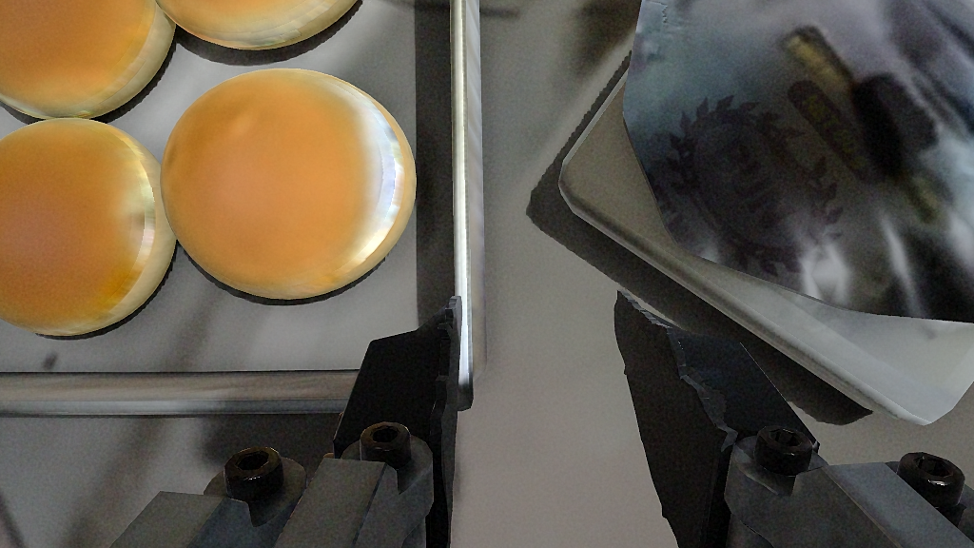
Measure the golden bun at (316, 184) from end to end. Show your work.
True size ≈ 11.0 cm
Opposite edges: (159, 184), (416, 184)
Size in pixels = 416 - 159 = 257 px
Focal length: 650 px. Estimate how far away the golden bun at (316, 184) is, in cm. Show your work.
Depth = focal length · true size / size in pixels = 650 · 11.0 / 257 = 27.8 cm
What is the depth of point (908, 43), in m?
0.212
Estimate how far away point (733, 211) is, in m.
0.214
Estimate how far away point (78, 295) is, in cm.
28.5
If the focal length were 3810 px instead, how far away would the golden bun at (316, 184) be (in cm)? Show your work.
Depth = focal length · true size / size in pixels = 3810 · 11.0 / 257 = 163.1 cm
